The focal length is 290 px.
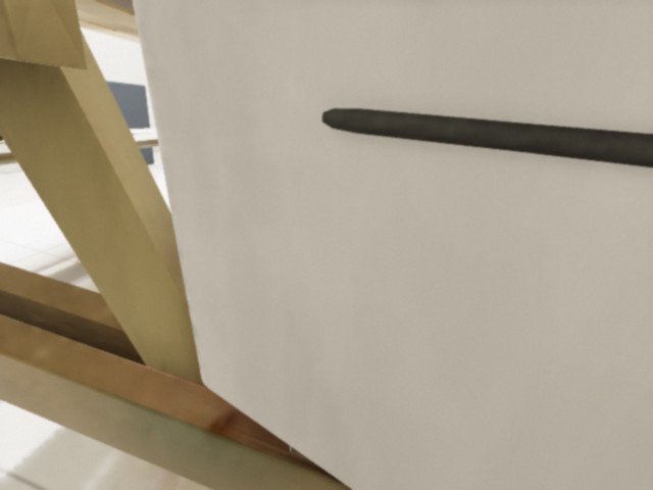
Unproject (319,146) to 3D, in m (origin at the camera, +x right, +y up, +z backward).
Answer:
(-0.002, 0.029, -0.084)

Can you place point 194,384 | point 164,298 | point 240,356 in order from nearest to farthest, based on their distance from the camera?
point 240,356 < point 164,298 < point 194,384

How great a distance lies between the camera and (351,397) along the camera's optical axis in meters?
0.119

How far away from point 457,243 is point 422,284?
0.016 m

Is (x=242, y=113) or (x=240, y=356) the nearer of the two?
(x=242, y=113)

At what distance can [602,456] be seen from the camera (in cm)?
7.9

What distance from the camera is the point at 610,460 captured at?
78 millimetres

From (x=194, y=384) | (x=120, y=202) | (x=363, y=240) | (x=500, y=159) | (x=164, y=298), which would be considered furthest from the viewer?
(x=194, y=384)

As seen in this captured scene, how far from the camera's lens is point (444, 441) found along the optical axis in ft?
0.341

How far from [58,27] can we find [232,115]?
0.109 meters

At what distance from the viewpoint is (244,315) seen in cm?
13.5

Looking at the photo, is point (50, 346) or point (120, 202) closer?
point (120, 202)

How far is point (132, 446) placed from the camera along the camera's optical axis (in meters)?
0.232

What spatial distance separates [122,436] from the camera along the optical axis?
229mm

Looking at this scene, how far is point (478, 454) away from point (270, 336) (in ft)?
0.290

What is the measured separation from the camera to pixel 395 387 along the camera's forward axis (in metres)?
0.105

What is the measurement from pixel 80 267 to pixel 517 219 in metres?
1.270

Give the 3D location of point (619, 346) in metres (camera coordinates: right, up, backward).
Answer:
(0.068, -0.024, -0.067)

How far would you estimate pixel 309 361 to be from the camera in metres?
0.124

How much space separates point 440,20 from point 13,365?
0.350 m

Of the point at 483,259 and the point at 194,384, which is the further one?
the point at 194,384

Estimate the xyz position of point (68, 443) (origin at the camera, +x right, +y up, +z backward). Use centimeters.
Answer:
(-46.4, -35.7, -52.1)

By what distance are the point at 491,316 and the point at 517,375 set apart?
20 millimetres
